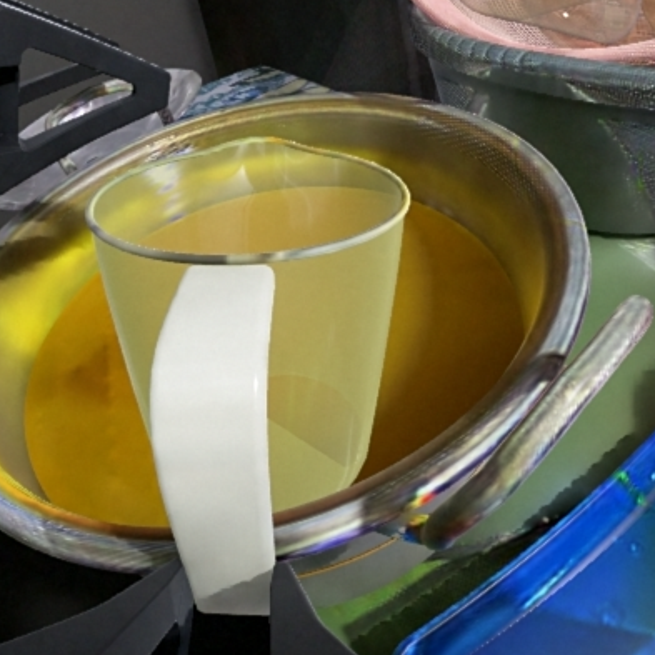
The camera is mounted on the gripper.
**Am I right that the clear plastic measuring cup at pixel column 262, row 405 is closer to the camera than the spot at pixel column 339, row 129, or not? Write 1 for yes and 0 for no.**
1

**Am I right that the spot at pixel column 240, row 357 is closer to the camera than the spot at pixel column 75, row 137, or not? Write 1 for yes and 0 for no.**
1

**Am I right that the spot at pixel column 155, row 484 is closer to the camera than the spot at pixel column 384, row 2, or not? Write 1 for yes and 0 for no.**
1

